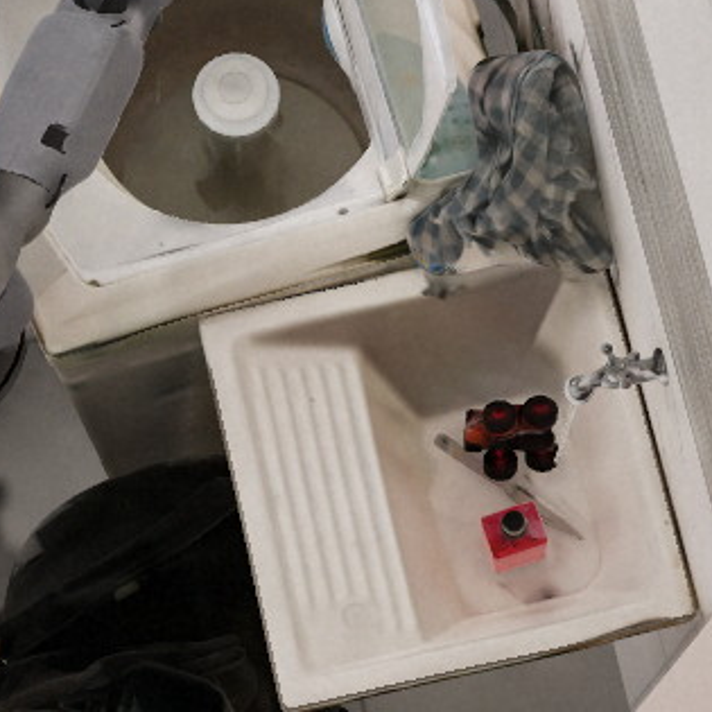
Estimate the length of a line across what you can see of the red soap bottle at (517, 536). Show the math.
Actual size: about 6.8 cm
Edge pixels: (486, 547), (544, 527)
Size in the image = sqrt((544 - 486)^2 + (547 - 527)^2) = 61 px
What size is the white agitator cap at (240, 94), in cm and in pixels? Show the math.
Actual size: about 10.0 cm
Edge pixels: (192, 94), (279, 94)
Size in the image = 279 - 192 = 87 px
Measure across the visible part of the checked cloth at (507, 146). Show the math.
Actual size: about 22.3 cm
Edge pixels: (506, 54), (510, 264)
Size in the image = sqrt((510 - 506)^2 + (264 - 54)^2) = 210 px
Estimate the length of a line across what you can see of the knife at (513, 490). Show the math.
Actual size: about 20.9 cm
Edge pixels: (436, 436), (585, 540)
Size in the image = sqrt((585 - 436)^2 + (540 - 436)^2) = 182 px
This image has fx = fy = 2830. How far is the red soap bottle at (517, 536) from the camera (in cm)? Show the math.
Distance from the camera = focal length * actual size / size in the image = 2830 * 6.8 / 61 = 315.5 cm
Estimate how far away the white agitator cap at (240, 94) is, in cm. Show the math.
Distance from the camera = focal length * actual size / size in the image = 2830 * 10.0 / 87 = 325.3 cm
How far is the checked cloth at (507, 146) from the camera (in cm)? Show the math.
Distance from the camera = focal length * actual size / size in the image = 2830 * 22.3 / 210 = 300.5 cm
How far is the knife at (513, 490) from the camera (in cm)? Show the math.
Distance from the camera = focal length * actual size / size in the image = 2830 * 20.9 / 182 = 325.0 cm
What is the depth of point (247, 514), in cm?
302.7
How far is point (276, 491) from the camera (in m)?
3.049
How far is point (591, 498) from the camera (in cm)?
323.9
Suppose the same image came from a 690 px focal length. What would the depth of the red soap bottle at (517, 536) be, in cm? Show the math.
Distance from the camera = focal length * actual size / size in the image = 690 * 6.8 / 61 = 76.9 cm
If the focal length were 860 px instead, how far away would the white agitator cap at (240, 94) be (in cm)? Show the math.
Distance from the camera = focal length * actual size / size in the image = 860 * 10.0 / 87 = 98.9 cm
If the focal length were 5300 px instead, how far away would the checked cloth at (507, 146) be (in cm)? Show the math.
Distance from the camera = focal length * actual size / size in the image = 5300 * 22.3 / 210 = 562.8 cm
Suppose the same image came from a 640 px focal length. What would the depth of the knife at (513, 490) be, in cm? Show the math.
Distance from the camera = focal length * actual size / size in the image = 640 * 20.9 / 182 = 73.5 cm
